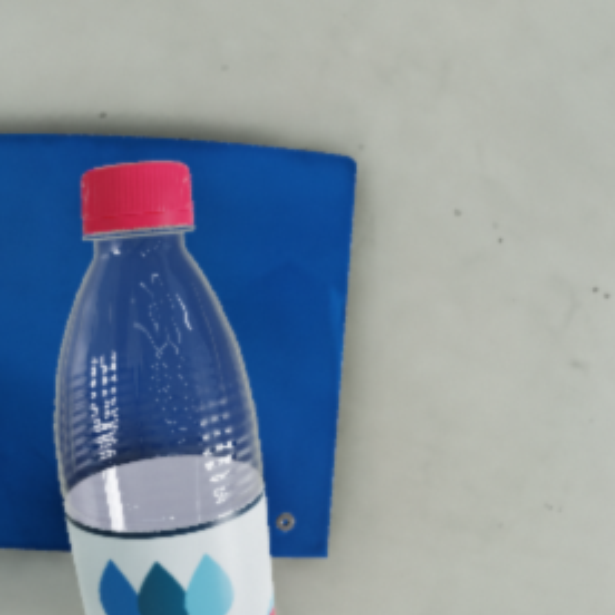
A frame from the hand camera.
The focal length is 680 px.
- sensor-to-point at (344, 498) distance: 26.8 centimetres.
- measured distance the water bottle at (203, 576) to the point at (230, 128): 16.5 centimetres.
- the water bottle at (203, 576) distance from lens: 17.5 centimetres.
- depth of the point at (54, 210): 23.3 centimetres.
